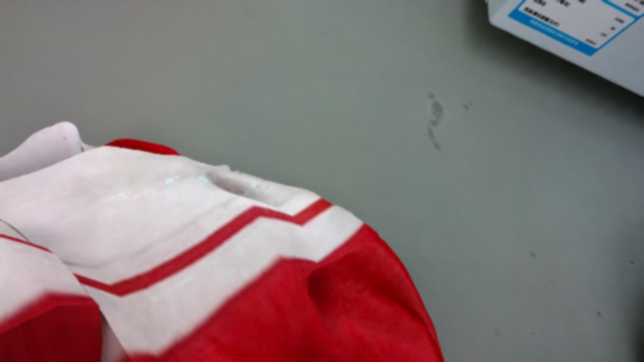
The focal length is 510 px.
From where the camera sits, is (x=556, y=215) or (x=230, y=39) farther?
(x=556, y=215)

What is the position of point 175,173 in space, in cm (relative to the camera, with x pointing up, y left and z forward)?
(0.2, 3.6, 12.3)

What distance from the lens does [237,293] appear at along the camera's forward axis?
114 millimetres

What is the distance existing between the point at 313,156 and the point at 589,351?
175 mm

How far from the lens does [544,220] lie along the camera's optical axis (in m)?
0.30

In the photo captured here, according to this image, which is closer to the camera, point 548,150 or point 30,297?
point 30,297

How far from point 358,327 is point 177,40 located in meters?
0.19

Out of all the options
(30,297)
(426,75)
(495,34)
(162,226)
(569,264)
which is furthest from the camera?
(495,34)

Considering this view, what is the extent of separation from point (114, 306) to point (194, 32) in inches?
7.86

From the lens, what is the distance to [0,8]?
22.4cm

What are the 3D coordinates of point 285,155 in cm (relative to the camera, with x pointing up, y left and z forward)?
(1.2, 1.8, 24.6)

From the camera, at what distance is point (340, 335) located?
0.379ft

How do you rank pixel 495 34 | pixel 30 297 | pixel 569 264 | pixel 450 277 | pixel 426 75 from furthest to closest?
pixel 495 34 → pixel 426 75 → pixel 569 264 → pixel 450 277 → pixel 30 297

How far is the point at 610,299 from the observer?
0.29 metres

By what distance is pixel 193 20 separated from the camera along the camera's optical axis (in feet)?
0.87

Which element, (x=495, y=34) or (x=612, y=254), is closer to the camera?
(x=612, y=254)

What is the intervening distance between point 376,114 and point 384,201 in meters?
0.06

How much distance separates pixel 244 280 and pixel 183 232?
0.02 m

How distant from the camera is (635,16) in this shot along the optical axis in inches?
11.85

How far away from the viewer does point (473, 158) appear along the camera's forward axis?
11.77 inches

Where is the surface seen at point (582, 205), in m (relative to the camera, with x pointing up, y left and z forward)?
(-0.015, -0.163, 0.318)

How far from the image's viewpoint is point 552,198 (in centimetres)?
31.0

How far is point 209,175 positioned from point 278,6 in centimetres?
19.1
